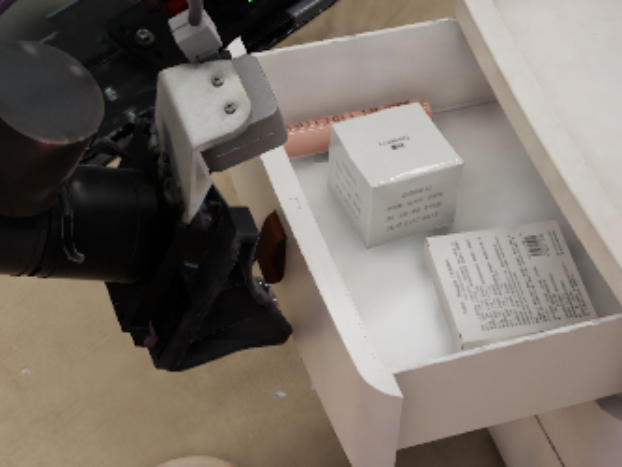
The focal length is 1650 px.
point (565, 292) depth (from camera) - 89cm.
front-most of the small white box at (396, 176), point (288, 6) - The small white box at (396, 176).
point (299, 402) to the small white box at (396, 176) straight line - 22cm.
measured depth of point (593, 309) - 89cm.
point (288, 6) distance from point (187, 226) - 56cm.
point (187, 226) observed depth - 79cm.
